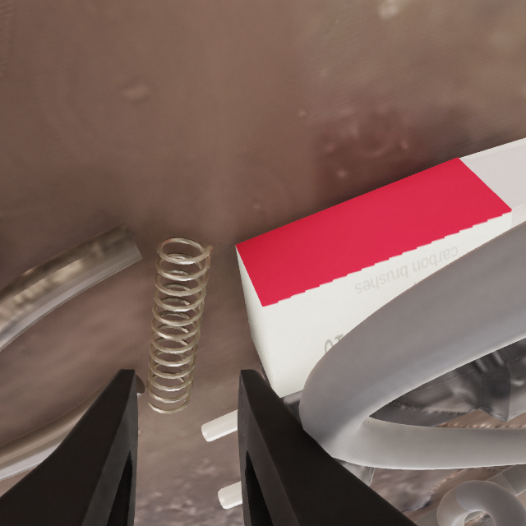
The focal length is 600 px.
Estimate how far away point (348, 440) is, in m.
0.08
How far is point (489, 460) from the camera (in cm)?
13.4
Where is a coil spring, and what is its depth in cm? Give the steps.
Position in the image: (191, 358)
Endpoints: (150, 322), (199, 328)
Apparent size = sqrt((199 - 150)^2 + (328 - 322)^2) = 49 px
True size ≈ 1.1 cm
Distance = focal length * true size / apparent size = 600 * 1.1 / 49 = 13.5 cm
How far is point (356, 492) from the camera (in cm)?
6.8
